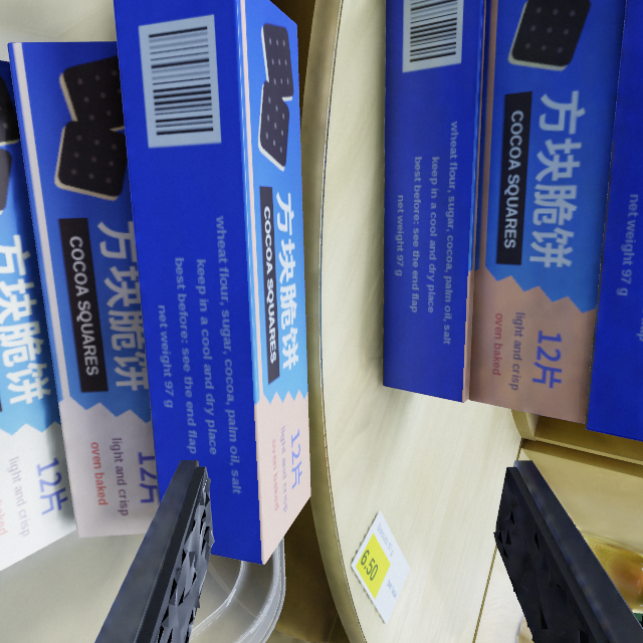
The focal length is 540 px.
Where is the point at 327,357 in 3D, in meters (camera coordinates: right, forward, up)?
(0.003, 0.248, -0.016)

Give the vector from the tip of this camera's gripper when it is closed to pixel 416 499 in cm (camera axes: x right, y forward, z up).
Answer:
(5.5, 22.9, -7.5)

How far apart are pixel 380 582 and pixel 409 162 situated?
0.788ft

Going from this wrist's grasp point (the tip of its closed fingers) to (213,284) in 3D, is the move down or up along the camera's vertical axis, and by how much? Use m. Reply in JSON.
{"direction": "up", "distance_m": 0.056}

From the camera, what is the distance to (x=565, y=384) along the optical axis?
0.243 metres

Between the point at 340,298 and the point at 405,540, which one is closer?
the point at 340,298

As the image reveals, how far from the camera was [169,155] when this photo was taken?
187 millimetres

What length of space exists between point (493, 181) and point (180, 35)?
14.4 cm

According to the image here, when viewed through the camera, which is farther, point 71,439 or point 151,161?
point 71,439

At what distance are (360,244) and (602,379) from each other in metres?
0.123

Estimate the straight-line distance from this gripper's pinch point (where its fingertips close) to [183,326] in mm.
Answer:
103

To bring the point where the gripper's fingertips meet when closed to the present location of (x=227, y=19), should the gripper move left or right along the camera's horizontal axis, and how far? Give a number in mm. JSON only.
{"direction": "left", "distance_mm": 38}

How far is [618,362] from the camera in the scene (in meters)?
0.225

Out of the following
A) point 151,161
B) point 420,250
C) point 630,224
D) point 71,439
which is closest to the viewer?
point 151,161

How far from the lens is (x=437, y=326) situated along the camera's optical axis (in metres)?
0.268

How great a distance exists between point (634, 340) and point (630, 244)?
3.9cm

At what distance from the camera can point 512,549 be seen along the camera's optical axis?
116mm

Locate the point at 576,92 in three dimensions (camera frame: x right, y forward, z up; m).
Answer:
(0.103, 0.217, 0.093)

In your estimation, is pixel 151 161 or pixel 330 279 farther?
pixel 330 279

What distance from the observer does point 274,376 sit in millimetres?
210

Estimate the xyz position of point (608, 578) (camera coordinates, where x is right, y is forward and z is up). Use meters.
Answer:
(0.049, 0.092, -0.044)

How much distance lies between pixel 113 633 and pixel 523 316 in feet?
0.701

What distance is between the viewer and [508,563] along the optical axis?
0.391ft

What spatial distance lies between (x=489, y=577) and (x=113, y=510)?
1.384ft

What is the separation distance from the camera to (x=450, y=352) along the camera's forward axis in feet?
0.874

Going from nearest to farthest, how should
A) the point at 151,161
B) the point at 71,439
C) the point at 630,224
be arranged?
1. the point at 151,161
2. the point at 630,224
3. the point at 71,439

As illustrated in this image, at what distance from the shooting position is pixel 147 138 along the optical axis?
0.188 metres
